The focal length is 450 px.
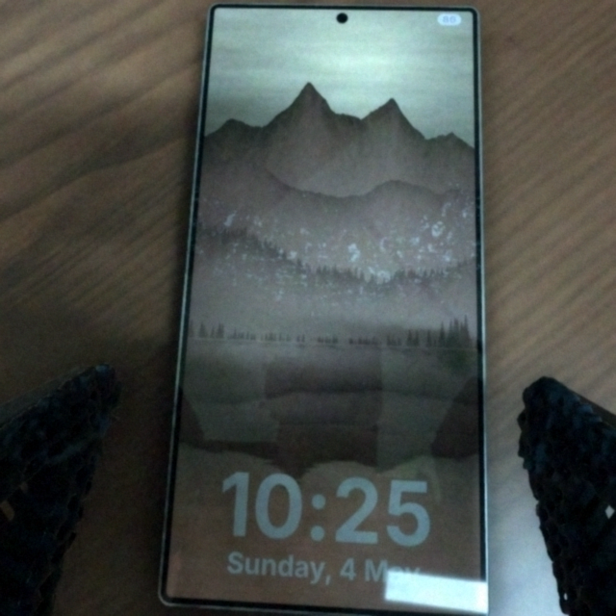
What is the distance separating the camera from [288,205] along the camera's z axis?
121mm

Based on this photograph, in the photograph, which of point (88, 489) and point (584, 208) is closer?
point (88, 489)

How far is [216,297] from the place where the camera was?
117 mm

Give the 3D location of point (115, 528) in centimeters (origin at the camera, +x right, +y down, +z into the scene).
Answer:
(-5.0, 5.8, 11.8)

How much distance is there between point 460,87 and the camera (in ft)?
0.408

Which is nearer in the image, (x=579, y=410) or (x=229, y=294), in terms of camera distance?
(x=579, y=410)

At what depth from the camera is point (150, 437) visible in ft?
0.399

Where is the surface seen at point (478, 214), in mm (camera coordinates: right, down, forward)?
(45, -25, 119)

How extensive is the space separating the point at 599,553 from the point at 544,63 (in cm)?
13.4

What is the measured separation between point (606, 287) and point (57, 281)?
15.6 cm

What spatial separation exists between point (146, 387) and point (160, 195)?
56mm

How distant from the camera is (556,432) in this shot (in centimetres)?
8.4

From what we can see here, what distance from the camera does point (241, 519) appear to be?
4.29 inches

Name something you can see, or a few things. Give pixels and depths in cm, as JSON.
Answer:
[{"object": "smartphone", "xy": [306, 444], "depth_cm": 11.1}]

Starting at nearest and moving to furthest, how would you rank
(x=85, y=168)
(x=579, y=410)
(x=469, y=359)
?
(x=579, y=410), (x=469, y=359), (x=85, y=168)

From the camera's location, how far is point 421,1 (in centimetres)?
14.2

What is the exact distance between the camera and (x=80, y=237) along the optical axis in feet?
0.433

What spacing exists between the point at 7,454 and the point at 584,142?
0.160 metres
